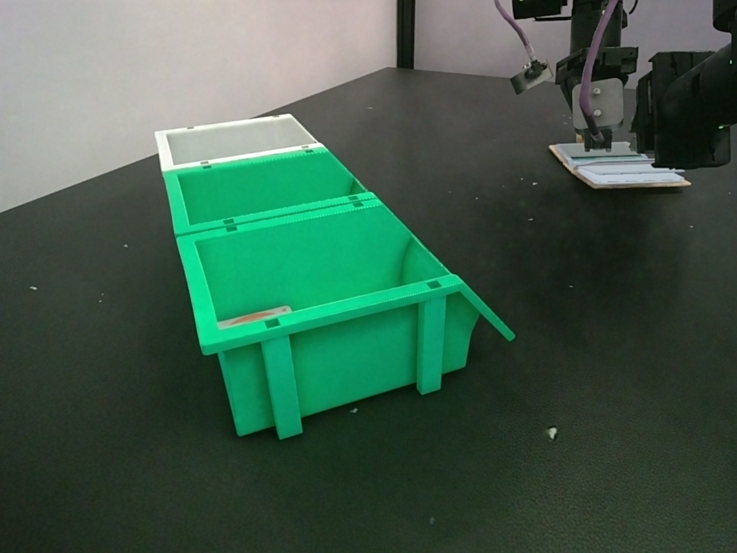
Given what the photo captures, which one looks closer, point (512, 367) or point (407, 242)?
point (512, 367)

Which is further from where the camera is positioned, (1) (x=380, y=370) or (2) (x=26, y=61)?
(2) (x=26, y=61)

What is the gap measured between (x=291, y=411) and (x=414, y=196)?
34.3 centimetres

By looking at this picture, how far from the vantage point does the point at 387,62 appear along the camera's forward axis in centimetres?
118.2

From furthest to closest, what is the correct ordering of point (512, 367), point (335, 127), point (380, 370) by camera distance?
point (335, 127) > point (512, 367) > point (380, 370)

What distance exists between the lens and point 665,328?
37.6 centimetres

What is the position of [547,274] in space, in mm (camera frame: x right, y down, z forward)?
(147, -2, 440)

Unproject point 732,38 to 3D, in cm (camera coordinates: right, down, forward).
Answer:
(24.4, -16.0, 35.8)

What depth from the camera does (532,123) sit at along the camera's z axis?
793 mm

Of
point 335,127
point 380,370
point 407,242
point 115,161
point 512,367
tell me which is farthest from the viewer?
point 335,127

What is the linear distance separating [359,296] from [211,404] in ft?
0.401

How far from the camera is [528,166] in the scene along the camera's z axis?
64.7 cm

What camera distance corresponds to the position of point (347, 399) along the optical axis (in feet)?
1.036

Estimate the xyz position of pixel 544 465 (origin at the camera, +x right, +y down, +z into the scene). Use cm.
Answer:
(9.3, 10.0, 28.2)

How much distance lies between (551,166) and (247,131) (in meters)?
0.360

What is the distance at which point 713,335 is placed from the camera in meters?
0.368

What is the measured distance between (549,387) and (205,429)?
20.8 cm

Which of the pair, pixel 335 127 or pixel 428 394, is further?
pixel 335 127

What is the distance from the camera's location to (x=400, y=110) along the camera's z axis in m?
0.870

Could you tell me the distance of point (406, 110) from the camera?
872 mm

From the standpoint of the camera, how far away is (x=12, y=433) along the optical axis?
0.310 metres

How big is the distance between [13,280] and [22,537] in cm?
27.0

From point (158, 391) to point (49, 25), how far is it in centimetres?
46.8
